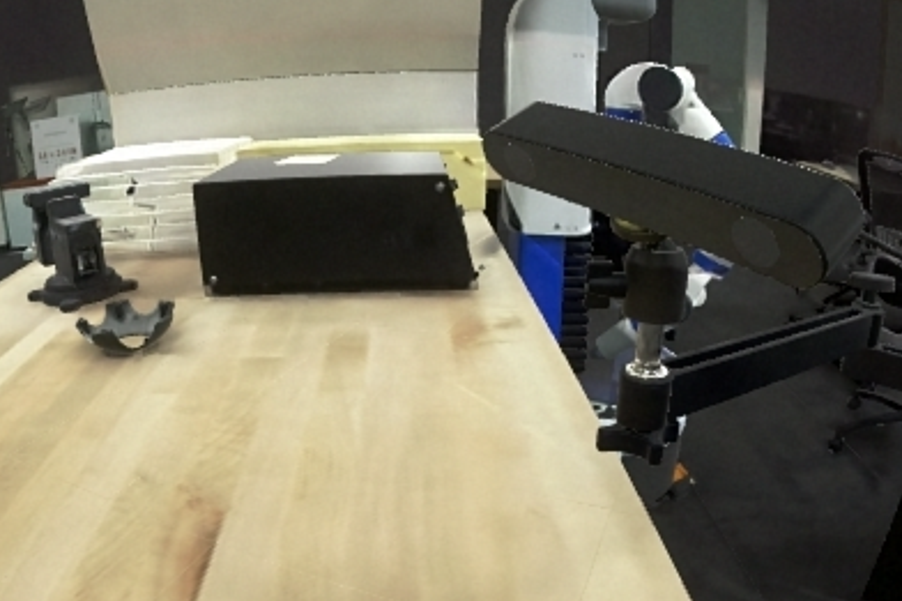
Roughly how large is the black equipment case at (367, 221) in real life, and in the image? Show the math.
True size ≈ 32.6 cm
Opposite edges: (195, 227), (462, 219)
Apparent size = √((462 − 195)² + (227 − 219)²) = 267 px
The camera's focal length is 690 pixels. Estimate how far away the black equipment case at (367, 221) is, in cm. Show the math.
Depth = focal length × true size / apparent size = 690 × 32.6 / 267 = 84.2 cm
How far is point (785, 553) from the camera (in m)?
1.657
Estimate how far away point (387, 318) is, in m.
0.773
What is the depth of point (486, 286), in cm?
88.3
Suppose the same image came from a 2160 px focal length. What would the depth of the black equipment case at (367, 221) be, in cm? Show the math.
Depth = focal length × true size / apparent size = 2160 × 32.6 / 267 = 263.7 cm
